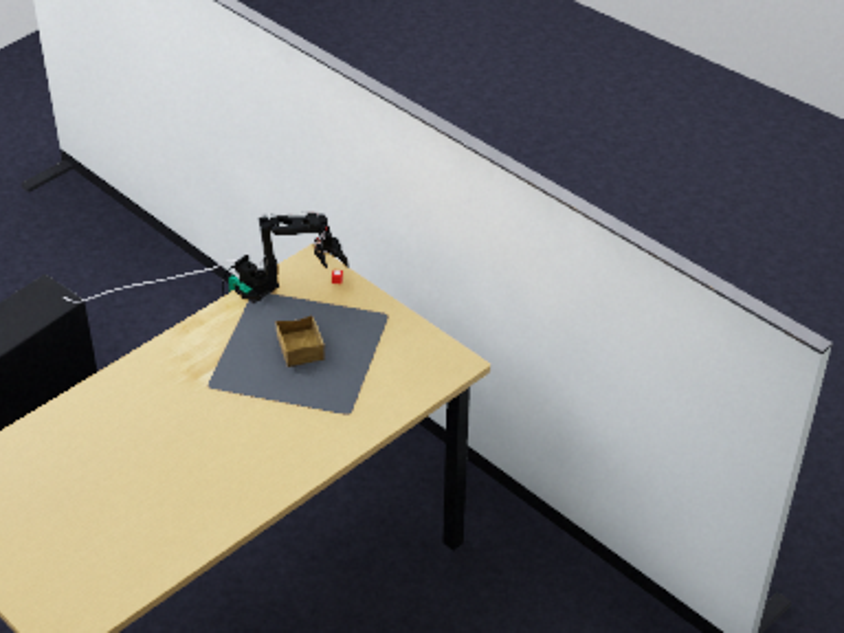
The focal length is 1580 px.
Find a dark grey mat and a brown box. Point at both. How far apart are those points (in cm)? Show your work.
Dark grey mat: pixel (260, 374), depth ≈ 416.3 cm
Brown box: pixel (297, 352), depth ≈ 415.7 cm
Gap in the image plane ≈ 11.4 cm
Depth gap = 416.3 - 415.7 = 0.6 cm
Distance = sqrt(gap in the image plane^2 + depth gap^2) = sqrt(11.4^2 + 0.6^2) = 11.4 cm
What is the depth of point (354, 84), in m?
4.382
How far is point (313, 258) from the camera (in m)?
4.500
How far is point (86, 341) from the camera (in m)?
5.035
